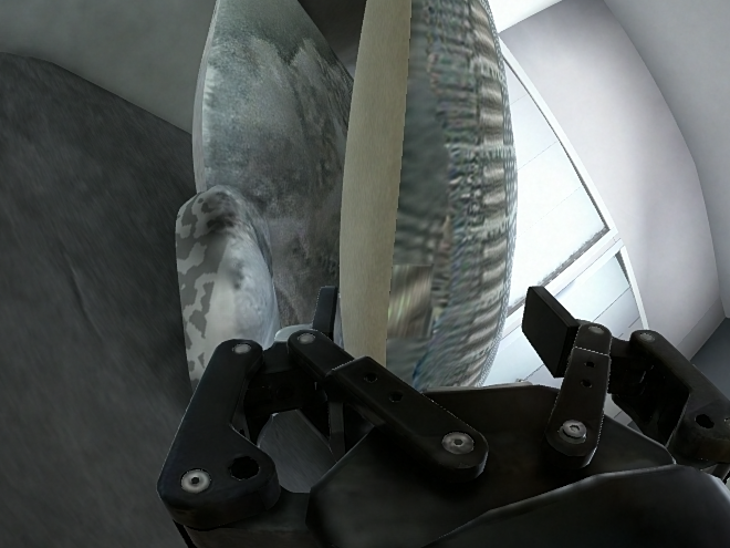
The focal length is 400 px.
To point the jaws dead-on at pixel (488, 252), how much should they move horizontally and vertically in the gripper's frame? Depth aside, aligning with pixel (488, 252) needs a move of 3.3cm to the right and 1.1cm up.
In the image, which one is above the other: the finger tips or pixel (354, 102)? In the image, pixel (354, 102) is above the finger tips.
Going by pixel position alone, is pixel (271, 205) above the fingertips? Yes.
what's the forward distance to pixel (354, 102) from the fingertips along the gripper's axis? Along where the gripper points, the separation between its tips and pixel (354, 102) is 6.3cm.
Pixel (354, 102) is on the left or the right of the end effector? Measured against the claw, pixel (354, 102) lies left.
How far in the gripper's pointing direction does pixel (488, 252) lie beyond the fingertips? Ignoring sideways offset, pixel (488, 252) is ahead of the fingertips along the tool axis by 2.8cm.
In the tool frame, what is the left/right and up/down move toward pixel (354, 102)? Aligning the claw with pixel (354, 102) in the gripper's own frame takes 3.2cm to the left and 8.4cm up.
